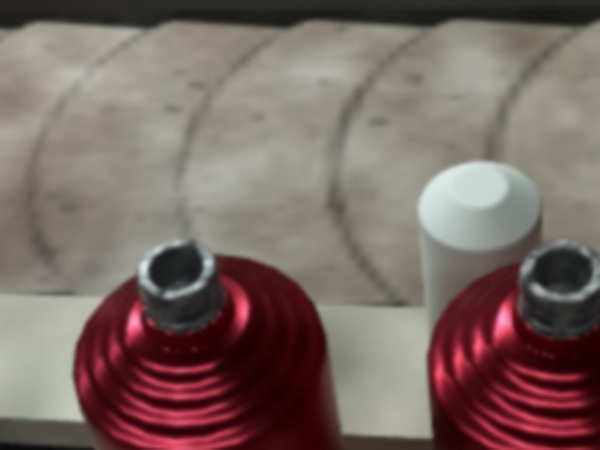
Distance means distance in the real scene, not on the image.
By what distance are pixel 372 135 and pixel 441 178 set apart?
189mm

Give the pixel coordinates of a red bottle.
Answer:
(529, 354)

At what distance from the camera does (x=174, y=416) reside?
454 mm

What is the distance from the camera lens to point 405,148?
2.483 ft

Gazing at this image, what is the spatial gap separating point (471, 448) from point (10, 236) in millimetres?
359

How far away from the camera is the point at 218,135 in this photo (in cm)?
77.8

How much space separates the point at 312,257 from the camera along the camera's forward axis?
0.717 m

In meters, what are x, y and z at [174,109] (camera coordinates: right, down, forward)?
(-0.064, -0.059, 0.795)

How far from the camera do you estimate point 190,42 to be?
2.718 ft

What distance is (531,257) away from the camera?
0.437m

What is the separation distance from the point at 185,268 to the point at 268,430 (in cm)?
5.4

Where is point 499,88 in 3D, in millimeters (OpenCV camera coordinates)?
(99, -68, 777)

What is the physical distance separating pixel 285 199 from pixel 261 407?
0.295 metres

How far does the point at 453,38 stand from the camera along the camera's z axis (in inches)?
31.76

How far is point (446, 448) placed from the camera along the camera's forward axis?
466 mm
